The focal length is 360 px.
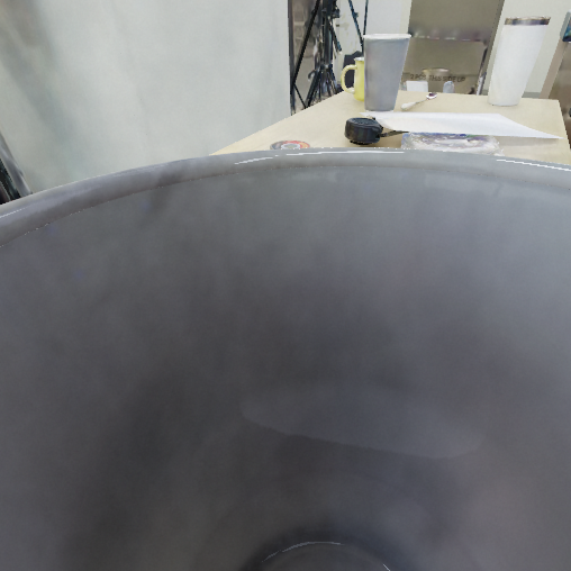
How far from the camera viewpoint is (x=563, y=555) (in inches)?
2.27

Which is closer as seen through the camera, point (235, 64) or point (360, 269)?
point (360, 269)

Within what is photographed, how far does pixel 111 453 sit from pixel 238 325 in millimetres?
30

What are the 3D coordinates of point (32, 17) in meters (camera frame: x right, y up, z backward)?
(-0.818, 0.866, -1.228)

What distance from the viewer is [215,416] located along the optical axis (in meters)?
0.077

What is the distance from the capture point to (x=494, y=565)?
7.7 centimetres

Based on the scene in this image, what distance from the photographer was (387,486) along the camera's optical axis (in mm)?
101

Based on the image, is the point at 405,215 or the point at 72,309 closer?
the point at 72,309

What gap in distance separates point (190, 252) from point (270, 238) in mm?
15

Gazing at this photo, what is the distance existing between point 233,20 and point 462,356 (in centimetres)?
181.3

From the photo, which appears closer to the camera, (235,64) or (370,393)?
(370,393)

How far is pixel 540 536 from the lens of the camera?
0.207 ft

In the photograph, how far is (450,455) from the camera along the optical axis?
0.082m

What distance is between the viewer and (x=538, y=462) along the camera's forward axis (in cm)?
6.2

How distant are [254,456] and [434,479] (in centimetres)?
4.6

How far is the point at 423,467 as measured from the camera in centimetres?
9.0

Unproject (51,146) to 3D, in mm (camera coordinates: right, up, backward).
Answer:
(-972, 576, -1565)
